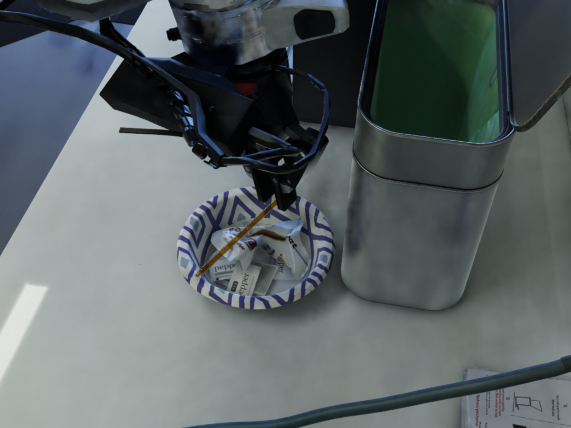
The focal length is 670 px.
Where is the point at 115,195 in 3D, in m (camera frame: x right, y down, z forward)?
(-0.186, -0.020, 0.740)

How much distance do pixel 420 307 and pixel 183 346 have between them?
0.225m

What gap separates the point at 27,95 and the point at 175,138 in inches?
64.07

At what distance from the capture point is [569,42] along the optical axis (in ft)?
1.489

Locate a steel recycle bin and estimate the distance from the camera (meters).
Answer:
[438,93], 0.731 meters

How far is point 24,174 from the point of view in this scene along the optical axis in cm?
198.8

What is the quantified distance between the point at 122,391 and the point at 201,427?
0.555 ft

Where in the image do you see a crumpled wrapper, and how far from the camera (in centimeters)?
(288, 234), 65.9 centimeters

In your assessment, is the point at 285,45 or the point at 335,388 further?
the point at 335,388

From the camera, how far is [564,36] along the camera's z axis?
465 millimetres

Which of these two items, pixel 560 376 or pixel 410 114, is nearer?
pixel 560 376

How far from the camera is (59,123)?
213.9 centimetres

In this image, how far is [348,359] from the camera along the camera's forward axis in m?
0.604

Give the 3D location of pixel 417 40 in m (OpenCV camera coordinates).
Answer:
(0.136, -0.180, 0.689)

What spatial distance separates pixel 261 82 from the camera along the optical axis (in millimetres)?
527

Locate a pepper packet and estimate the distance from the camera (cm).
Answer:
(266, 281), 65.5 cm

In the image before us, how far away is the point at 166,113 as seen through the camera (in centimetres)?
48.1

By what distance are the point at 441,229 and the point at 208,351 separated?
0.774ft

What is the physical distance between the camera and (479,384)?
37.4 cm

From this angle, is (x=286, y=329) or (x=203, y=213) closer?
(x=286, y=329)
